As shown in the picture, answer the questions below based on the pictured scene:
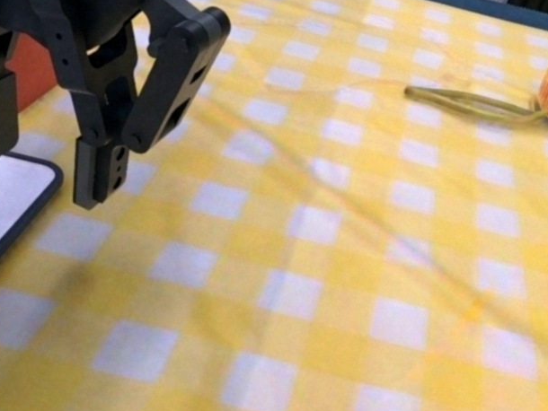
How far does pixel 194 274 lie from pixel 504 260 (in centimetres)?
17.2

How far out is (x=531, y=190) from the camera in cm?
40.4

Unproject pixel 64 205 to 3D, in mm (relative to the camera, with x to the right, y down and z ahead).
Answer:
(-105, 0, 332)

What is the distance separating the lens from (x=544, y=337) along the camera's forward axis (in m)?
0.296

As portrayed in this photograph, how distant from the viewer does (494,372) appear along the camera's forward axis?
0.901ft

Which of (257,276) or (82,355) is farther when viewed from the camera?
(257,276)

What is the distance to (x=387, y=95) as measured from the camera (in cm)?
48.3

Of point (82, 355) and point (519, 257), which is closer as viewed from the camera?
point (82, 355)

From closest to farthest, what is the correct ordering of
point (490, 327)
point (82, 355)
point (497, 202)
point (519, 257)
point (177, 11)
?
1. point (177, 11)
2. point (82, 355)
3. point (490, 327)
4. point (519, 257)
5. point (497, 202)

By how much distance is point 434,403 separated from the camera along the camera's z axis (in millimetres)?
258

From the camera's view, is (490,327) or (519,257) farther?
(519,257)

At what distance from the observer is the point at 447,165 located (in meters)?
0.415

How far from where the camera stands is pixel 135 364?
0.258 meters

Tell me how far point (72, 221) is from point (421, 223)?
18.8cm

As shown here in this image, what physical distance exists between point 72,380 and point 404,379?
13.7cm

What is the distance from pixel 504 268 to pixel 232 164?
169mm

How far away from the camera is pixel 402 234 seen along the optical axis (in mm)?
346

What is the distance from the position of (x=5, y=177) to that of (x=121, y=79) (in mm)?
112

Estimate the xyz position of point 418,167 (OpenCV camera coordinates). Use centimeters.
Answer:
(9.5, -2.5, 40.7)

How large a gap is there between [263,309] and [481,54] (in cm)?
39.8

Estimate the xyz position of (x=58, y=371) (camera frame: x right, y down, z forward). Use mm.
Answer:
(-84, 65, 252)

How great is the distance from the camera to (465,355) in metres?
0.281

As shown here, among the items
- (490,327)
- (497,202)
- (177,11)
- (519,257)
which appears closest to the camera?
(177,11)
